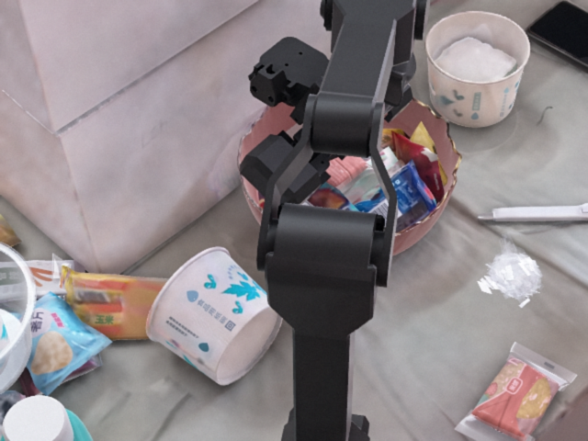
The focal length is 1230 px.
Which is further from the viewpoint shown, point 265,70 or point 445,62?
point 445,62

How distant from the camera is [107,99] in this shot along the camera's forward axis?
3.612 ft

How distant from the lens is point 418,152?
1.25 meters

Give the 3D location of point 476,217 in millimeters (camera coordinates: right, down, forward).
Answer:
(190, -3, 1279)

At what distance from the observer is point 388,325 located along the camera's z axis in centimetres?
119.8

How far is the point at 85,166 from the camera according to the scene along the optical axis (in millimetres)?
1122

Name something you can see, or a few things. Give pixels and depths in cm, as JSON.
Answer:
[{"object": "light blue crisp bag", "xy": [68, 346], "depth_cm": 114.4}, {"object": "crumpled plastic wrapper", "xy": [510, 265], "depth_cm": 121.3}, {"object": "white paper cup", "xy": [240, 326], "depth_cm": 109.4}, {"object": "snack pack", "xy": [499, 410], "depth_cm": 112.1}]

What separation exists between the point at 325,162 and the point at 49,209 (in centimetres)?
31.0

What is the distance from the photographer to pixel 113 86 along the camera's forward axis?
3.586ft

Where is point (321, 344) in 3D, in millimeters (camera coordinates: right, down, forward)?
(18, 83, 821)

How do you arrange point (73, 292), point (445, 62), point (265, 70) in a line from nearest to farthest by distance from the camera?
point (265, 70) → point (73, 292) → point (445, 62)

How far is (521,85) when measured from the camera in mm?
1398

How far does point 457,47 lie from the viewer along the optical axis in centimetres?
136.4

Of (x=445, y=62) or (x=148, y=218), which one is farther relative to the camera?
(x=445, y=62)

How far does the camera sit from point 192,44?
3.756ft

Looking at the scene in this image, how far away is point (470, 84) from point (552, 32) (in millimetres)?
191

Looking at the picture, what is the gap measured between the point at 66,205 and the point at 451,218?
0.40 meters

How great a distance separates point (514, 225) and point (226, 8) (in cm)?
37.6
